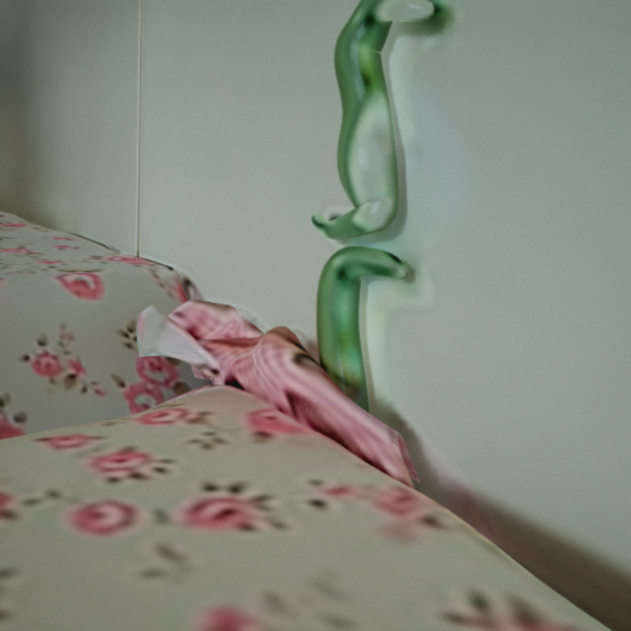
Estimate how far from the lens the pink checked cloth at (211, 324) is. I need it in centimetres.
33.7 cm
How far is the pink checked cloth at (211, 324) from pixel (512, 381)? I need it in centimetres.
17.1 cm
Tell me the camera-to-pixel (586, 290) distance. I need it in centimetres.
19.6 cm
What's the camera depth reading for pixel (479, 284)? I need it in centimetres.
22.4 cm
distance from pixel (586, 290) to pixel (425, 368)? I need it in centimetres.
7.1 cm
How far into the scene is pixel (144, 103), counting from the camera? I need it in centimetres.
39.3 cm
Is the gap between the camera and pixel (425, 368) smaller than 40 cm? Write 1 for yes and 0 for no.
1
